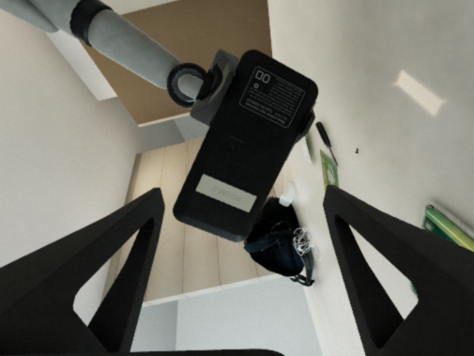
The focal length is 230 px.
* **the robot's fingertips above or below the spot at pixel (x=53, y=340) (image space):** above
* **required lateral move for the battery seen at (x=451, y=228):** right
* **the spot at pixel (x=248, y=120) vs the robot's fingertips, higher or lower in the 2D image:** higher
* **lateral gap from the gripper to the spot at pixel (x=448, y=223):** right by 153 mm
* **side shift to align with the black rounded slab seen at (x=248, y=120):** right by 4 mm
